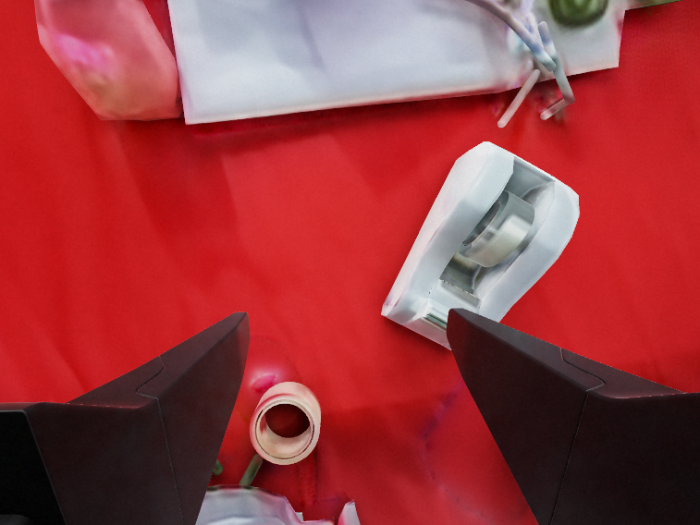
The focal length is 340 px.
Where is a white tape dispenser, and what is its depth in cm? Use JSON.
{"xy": [497, 249], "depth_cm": 15.5}
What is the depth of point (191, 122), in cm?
17.7
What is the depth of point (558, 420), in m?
0.07
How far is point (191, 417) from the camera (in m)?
0.07
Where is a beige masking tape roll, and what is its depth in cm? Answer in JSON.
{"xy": [260, 439], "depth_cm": 17.3}
